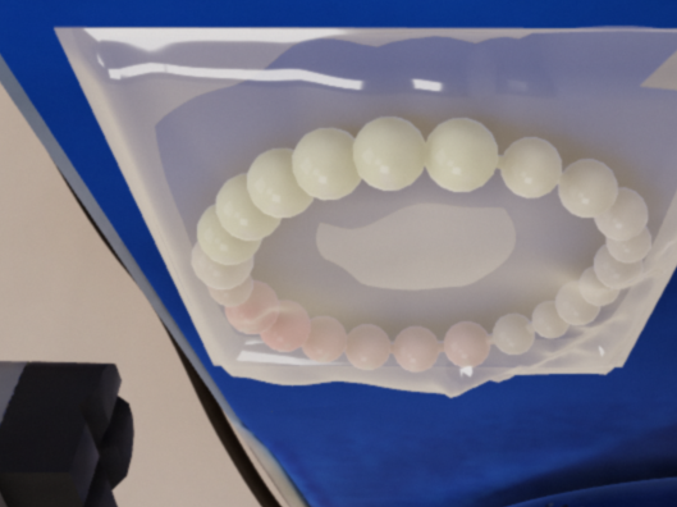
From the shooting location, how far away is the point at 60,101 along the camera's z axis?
0.107 m

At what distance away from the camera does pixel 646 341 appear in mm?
160

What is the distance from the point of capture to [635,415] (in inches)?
7.66

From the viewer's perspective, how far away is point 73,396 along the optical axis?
107mm

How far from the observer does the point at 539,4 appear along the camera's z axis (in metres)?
0.088

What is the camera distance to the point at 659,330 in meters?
0.156
